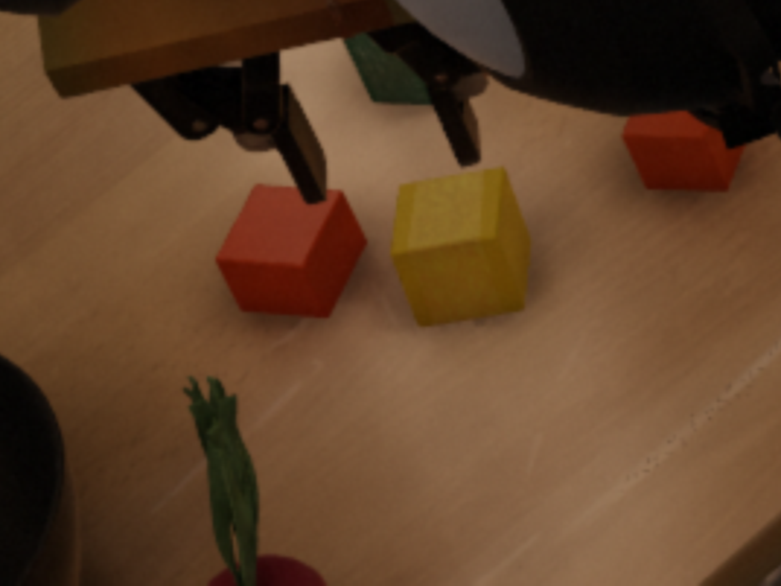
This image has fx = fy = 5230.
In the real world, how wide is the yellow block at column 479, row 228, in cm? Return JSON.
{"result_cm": 5}
